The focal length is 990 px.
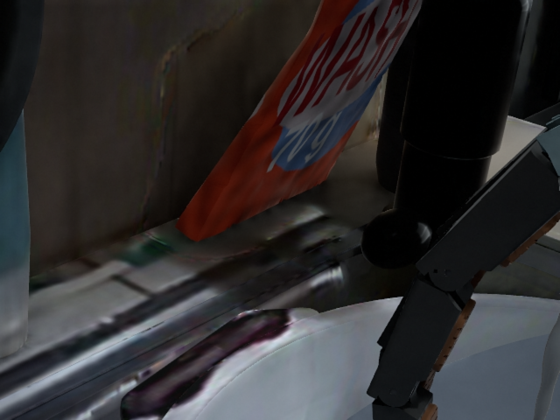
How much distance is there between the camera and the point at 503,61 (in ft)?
1.36

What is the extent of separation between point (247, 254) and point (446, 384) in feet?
0.38

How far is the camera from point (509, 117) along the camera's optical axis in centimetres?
65.9

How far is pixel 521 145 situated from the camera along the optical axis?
0.61 metres

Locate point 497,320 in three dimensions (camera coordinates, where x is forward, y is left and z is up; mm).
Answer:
(395, -87, -44)

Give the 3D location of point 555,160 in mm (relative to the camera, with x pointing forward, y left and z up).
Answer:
(280, -78, 14)

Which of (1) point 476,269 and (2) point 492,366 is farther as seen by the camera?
(2) point 492,366

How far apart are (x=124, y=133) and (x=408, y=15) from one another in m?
0.14

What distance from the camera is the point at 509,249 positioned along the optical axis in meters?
0.29

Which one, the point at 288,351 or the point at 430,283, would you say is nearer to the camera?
the point at 430,283

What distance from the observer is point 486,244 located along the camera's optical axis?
0.966 ft

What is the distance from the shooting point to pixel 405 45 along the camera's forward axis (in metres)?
0.49

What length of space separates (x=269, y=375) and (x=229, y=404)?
0.076ft

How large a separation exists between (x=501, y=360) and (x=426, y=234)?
8.0 cm

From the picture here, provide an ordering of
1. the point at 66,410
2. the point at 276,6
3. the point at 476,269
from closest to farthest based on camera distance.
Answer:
1. the point at 476,269
2. the point at 66,410
3. the point at 276,6

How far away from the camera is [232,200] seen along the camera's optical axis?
1.483ft

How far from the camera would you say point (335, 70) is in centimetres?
42.5

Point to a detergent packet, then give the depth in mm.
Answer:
(335,77), 431 mm
